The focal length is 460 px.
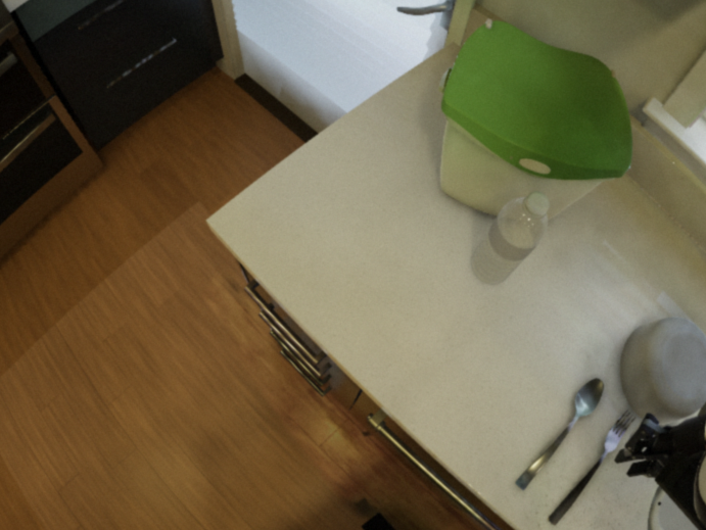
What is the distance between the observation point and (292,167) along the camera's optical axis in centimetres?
73.0

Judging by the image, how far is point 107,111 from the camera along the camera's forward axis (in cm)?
159.4

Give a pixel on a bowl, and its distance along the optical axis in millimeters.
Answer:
[673,373], 551 millimeters

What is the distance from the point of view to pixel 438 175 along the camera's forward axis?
0.737 meters

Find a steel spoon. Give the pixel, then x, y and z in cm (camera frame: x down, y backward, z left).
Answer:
(586, 394), at (19.8, -60.5, -34.9)

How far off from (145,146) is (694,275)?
6.536 ft

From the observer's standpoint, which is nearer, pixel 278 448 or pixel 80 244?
pixel 278 448

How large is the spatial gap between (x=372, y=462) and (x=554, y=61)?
1.275 m

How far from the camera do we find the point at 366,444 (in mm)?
1419

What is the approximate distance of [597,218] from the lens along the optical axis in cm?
72.2

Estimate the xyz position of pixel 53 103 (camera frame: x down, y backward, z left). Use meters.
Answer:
(-0.552, -1.295, 1.058)

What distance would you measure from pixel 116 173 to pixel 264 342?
39.19 inches

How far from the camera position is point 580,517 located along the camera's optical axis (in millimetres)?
538

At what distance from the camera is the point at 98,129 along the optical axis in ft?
5.303

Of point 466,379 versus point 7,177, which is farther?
point 7,177

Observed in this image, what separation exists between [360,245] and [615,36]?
558 mm

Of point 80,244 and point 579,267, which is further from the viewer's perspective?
point 80,244

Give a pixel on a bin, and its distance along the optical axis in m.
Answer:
(542, 113), 0.513 m

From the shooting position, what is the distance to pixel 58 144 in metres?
1.433

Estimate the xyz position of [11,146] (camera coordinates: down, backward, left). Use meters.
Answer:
(-0.398, -1.256, 1.205)

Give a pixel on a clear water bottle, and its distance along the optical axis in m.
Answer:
(503, 243), 0.552 m

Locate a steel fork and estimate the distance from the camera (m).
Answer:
(611,440), 0.576 m
